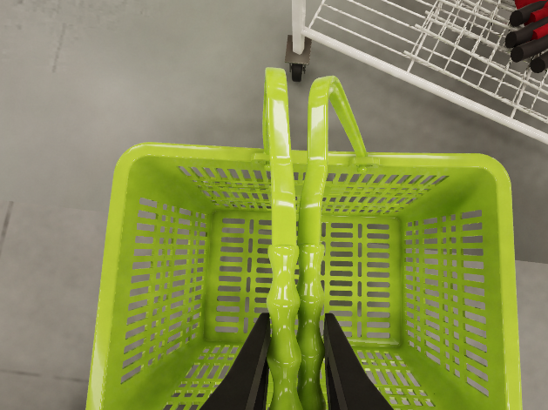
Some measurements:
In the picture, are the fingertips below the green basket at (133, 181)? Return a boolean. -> true
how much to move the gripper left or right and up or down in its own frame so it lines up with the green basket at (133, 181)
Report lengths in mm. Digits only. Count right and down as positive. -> (-148, +18)
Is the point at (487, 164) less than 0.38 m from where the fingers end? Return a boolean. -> true
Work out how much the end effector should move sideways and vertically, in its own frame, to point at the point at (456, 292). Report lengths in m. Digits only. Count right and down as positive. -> (+0.163, +0.131)
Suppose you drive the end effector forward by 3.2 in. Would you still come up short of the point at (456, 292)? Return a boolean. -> true
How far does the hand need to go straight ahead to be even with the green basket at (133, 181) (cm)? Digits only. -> 16.3
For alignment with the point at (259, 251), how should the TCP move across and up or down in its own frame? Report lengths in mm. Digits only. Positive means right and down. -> (-67, +229)
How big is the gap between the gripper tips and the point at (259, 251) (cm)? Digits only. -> 39.8
